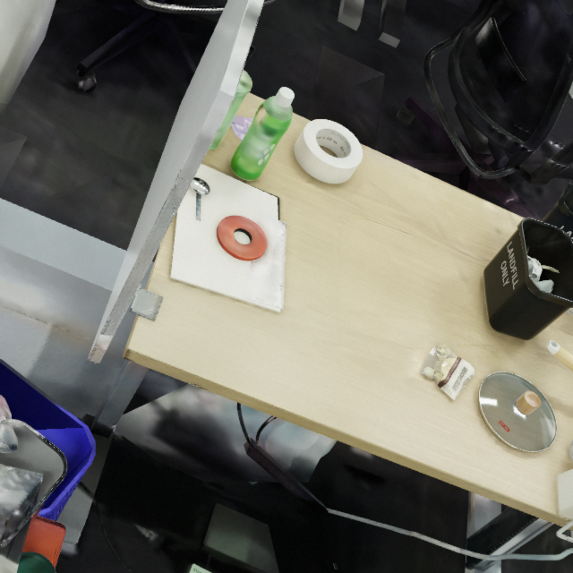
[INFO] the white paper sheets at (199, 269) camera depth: 1.74 meters.
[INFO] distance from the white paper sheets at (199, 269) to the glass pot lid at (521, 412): 0.64 meters.
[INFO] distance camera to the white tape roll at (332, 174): 2.01 meters.
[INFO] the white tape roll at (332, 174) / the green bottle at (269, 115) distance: 0.24 meters.
